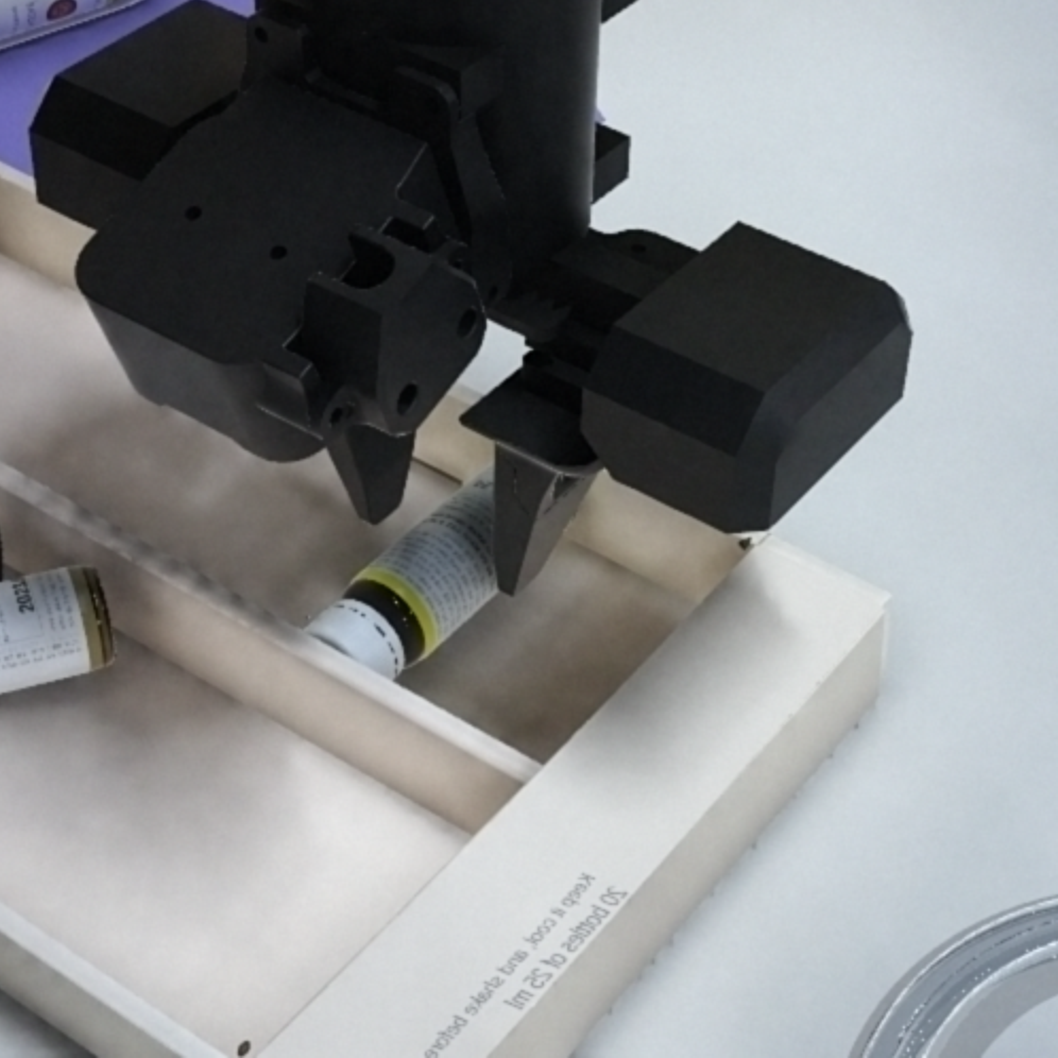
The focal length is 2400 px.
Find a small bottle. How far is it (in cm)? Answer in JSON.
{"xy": [436, 587], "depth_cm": 53.0}
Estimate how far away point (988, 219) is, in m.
0.69
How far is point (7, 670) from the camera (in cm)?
51.6
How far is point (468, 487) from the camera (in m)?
0.55
